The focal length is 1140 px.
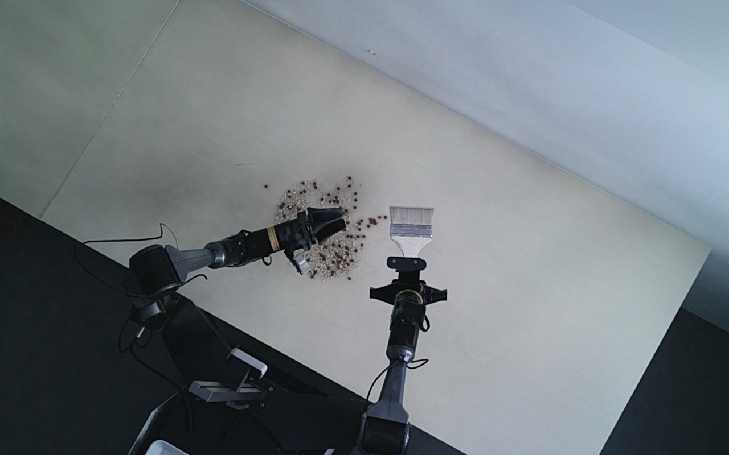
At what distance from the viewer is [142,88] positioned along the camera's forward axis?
2.765 meters

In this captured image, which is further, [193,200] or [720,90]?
[193,200]

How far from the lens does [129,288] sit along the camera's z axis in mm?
2254

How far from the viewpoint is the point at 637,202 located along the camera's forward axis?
2.638m

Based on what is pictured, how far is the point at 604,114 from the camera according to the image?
2.213 metres

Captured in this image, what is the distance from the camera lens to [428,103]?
8.982ft

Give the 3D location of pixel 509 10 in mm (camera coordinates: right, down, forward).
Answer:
(253, -379, 1982)

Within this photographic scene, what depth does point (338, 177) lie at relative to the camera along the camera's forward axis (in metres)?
2.712

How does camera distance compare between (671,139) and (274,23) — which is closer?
(671,139)

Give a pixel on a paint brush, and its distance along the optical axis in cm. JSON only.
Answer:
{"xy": [413, 220], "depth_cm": 252.4}

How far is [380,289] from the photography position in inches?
95.35

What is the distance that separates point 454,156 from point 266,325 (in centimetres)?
59.8

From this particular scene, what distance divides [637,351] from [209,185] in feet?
3.527

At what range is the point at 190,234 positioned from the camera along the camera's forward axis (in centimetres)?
269.8

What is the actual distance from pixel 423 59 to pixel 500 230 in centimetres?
46.2

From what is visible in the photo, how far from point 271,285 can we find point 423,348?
0.386m

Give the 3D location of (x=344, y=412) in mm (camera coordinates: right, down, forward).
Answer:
(-46, 420, 2588)

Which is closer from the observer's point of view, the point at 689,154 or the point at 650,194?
the point at 689,154
